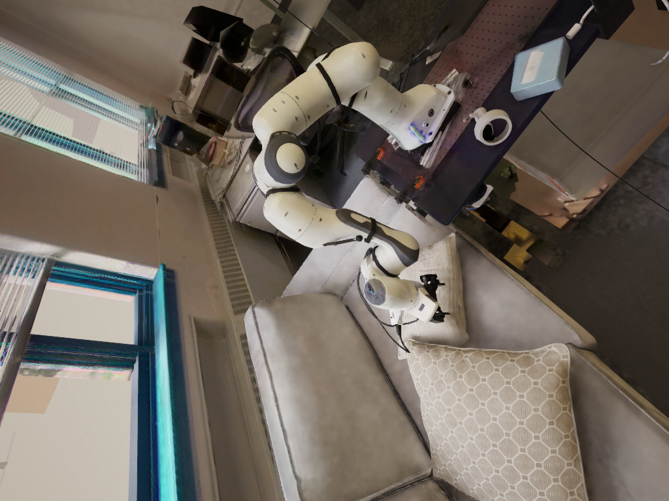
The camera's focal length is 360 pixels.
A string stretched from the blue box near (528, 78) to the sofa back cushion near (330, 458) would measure 1.2m.
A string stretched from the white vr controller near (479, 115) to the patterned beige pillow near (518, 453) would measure 0.9m.
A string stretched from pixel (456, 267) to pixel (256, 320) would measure 0.9m.
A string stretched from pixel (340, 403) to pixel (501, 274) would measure 0.7m.
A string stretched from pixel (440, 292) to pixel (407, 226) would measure 0.4m.
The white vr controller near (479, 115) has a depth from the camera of 1.0m.
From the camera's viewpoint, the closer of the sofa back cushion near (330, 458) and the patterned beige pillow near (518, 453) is the patterned beige pillow.
